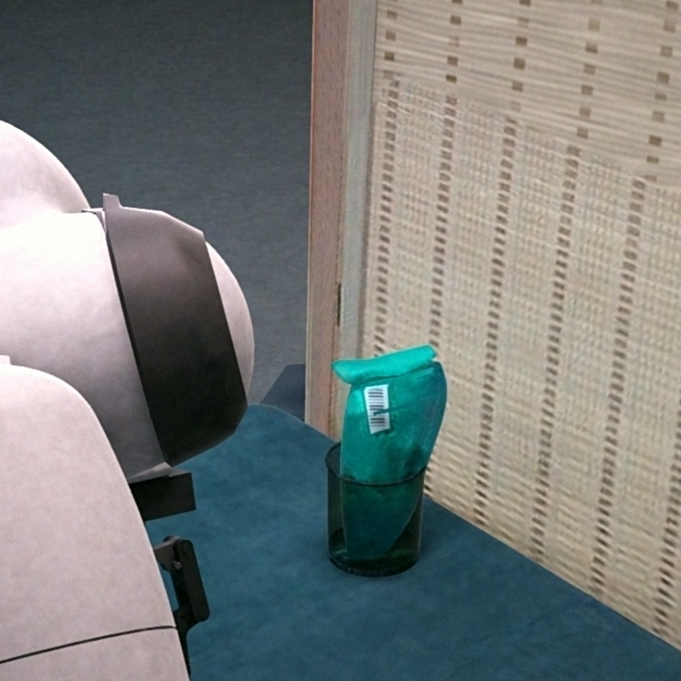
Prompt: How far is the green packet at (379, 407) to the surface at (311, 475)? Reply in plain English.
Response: The distance separating the green packet at (379, 407) and the surface at (311, 475) is roughly 0.23 m.

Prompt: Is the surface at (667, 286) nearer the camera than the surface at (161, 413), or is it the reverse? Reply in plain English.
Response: Looking at the surface at (667, 286) and the surface at (161, 413), the camera sits closer to the surface at (161, 413).

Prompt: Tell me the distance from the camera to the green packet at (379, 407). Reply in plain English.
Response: Seen from the camera, the green packet at (379, 407) lies at a depth of 1.55 m.

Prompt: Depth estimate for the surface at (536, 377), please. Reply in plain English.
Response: The distance from the camera to the surface at (536, 377) is 1.71 m.

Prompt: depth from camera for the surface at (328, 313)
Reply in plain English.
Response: The estimated depth of the surface at (328, 313) from the camera is 2.06 m.

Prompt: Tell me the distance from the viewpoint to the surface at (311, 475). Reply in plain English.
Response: The depth of the surface at (311, 475) is 1.76 m.

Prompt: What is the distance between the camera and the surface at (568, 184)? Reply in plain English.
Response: The surface at (568, 184) is at a depth of 1.62 m.

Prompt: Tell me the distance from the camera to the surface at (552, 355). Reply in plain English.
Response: The range from the camera to the surface at (552, 355) is 1.69 m.

